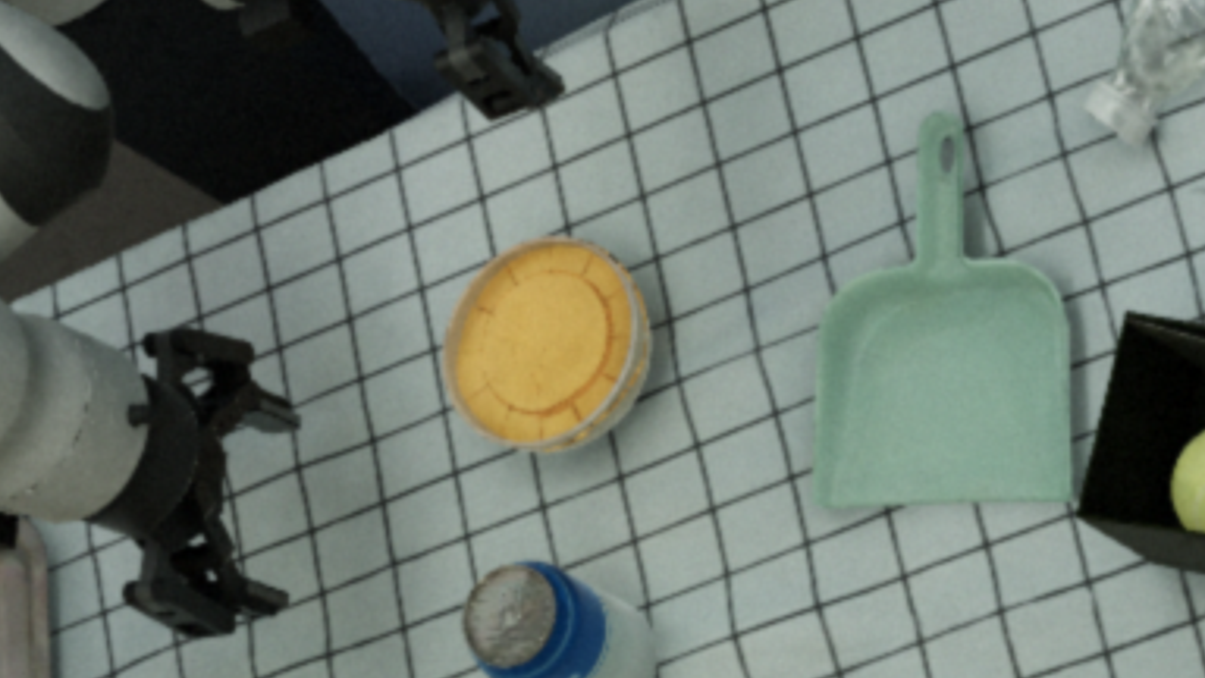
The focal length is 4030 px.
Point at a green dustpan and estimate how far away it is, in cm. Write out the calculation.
Location: (911, 403)
Edge pixels: (934, 113), (943, 505)
Size in the image = √((943 - 934)² + (505 - 113)²) = 392 px
Real size ≈ 20.3 cm
Distance = focal length × real size / size in the image = 4030 × 20.3 / 392 = 208.7 cm
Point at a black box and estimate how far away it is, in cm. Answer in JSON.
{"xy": [1190, 384], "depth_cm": 199.1}
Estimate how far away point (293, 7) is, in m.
1.813
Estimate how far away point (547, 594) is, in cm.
201.8
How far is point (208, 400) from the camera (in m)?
1.979
